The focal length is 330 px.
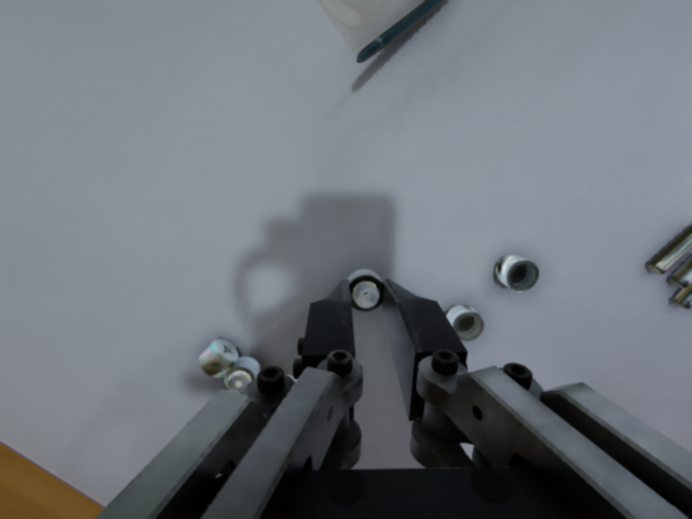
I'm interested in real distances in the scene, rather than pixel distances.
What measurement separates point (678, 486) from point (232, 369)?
0.150 m

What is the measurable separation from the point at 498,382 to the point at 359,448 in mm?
35

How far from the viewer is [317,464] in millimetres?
51

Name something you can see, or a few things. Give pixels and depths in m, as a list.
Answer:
- long metal cylinder (671, 258): 0.153 m
- stepped cylinder (364, 286): 0.123 m
- short hollow cylinder (523, 277): 0.154 m

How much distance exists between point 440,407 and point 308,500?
0.109ft

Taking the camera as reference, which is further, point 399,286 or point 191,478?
point 399,286

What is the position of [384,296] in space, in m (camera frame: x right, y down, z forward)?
(0.014, 0.014, 0.125)

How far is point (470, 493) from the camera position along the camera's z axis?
1.65 inches

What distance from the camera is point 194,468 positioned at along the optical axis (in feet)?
0.132

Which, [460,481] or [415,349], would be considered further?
[415,349]

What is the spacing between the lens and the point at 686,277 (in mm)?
156

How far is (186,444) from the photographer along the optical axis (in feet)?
0.141

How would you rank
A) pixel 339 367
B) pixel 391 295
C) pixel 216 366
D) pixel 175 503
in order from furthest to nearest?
pixel 216 366 → pixel 391 295 → pixel 339 367 → pixel 175 503

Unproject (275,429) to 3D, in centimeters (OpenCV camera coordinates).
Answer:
(-1.0, 2.3, 4.5)

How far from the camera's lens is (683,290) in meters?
0.161

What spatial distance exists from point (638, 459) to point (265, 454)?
0.157 feet

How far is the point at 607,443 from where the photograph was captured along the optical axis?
1.81 inches

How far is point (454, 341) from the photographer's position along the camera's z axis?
0.081 metres
